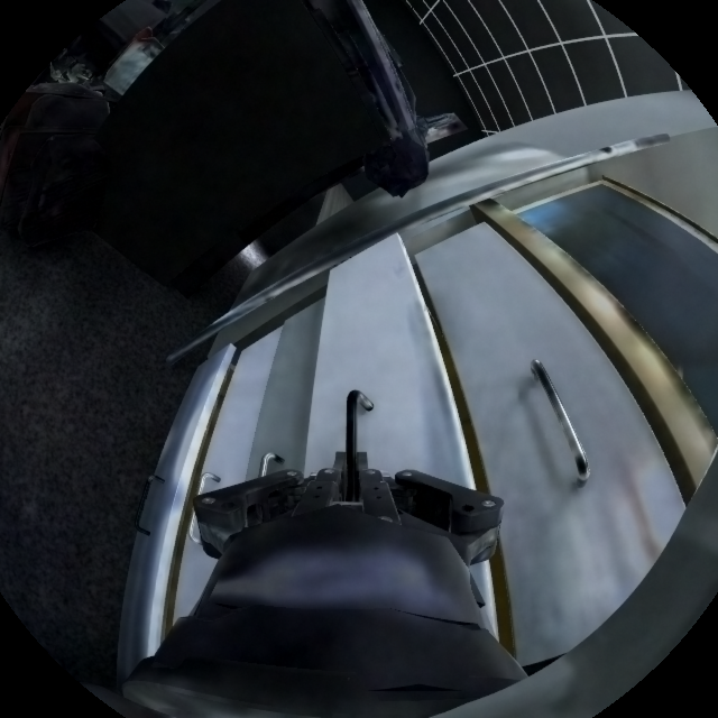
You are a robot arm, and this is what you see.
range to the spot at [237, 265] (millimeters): 1182
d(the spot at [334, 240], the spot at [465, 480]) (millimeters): 819
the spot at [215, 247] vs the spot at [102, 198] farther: spot at [215, 247]
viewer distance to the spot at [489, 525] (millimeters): 94
